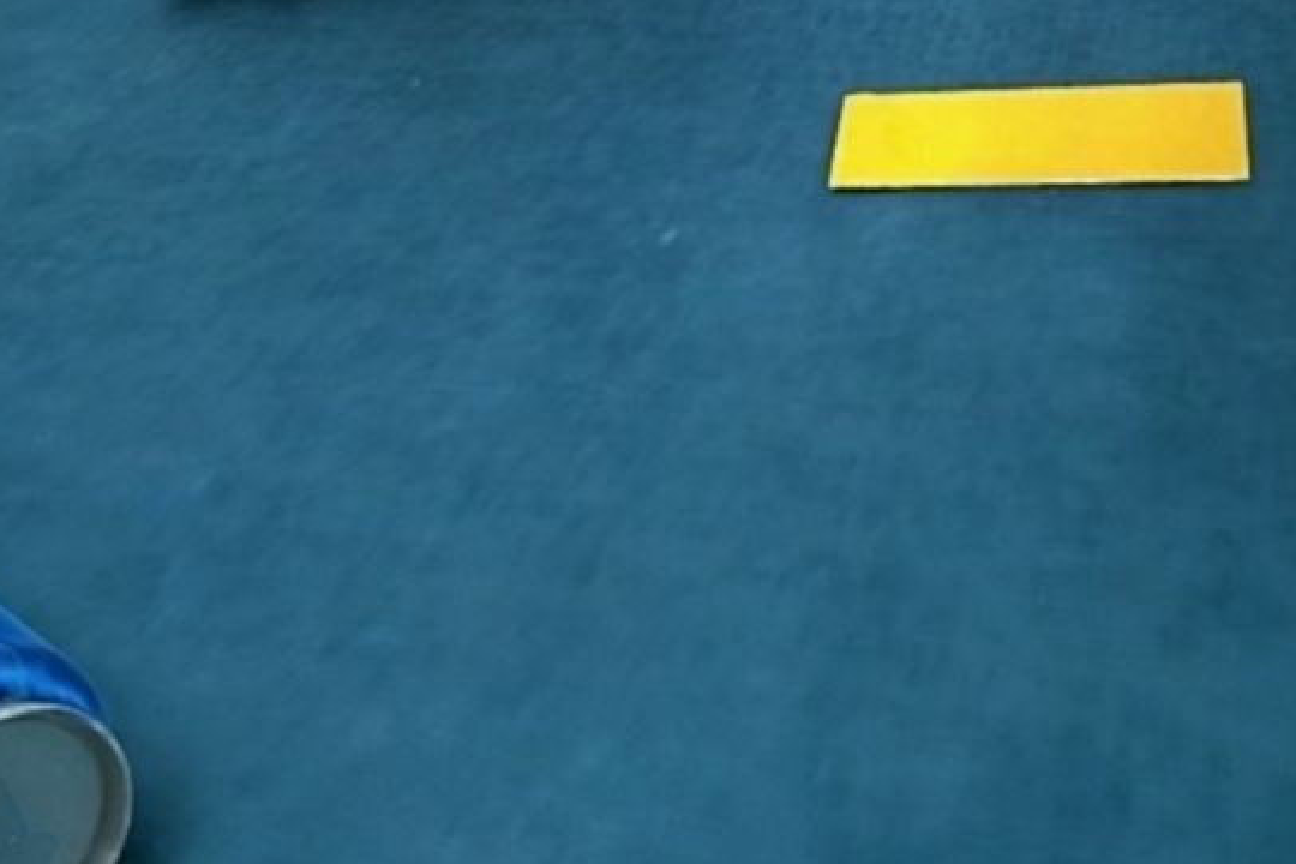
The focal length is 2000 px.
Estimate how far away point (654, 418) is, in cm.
46.1
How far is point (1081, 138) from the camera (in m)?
0.515
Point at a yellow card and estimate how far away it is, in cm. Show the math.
Location: (874, 126)
Edge pixels: (837, 138), (1245, 130)
Size in pixels = sqrt((1245 - 837)^2 + (138 - 130)^2) = 408 px
True size: about 10.4 cm
Depth = focal length * true size / size in pixels = 2000 * 10.4 / 408 = 51.0 cm
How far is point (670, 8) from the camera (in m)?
0.622
